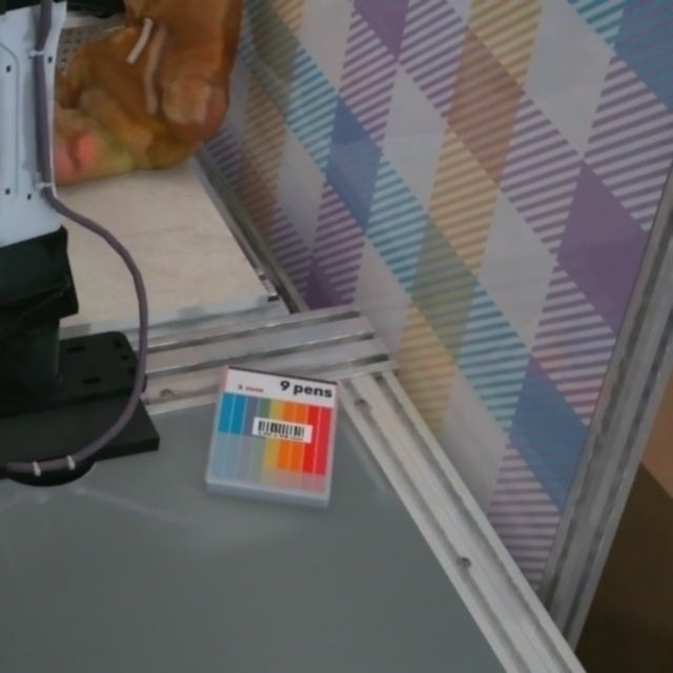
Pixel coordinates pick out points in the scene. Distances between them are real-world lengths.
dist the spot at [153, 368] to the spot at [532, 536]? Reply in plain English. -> It comes to 0.35 meters.
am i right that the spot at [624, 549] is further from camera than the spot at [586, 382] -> yes
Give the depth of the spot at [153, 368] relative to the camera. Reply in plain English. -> It's about 1.57 meters away.
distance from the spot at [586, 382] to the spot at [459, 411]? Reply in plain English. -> Somewhere around 0.21 meters.
